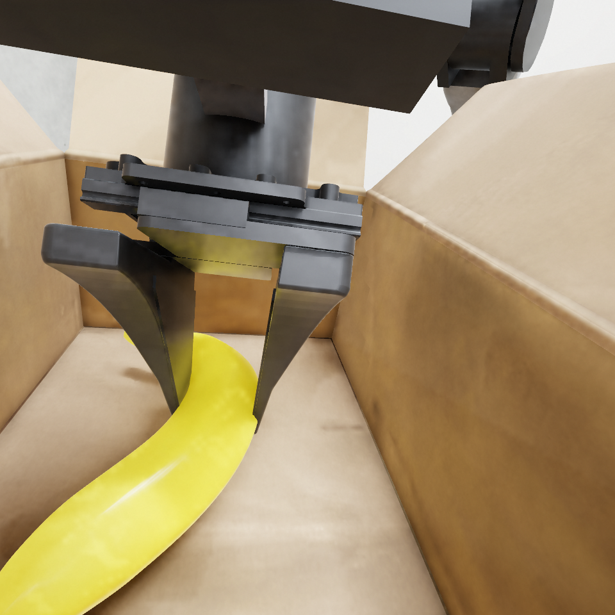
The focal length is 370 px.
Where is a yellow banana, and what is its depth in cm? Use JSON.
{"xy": [72, 557], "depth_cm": 10.7}
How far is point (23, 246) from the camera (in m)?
0.199
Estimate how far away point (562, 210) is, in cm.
13.0
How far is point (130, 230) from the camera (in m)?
0.263
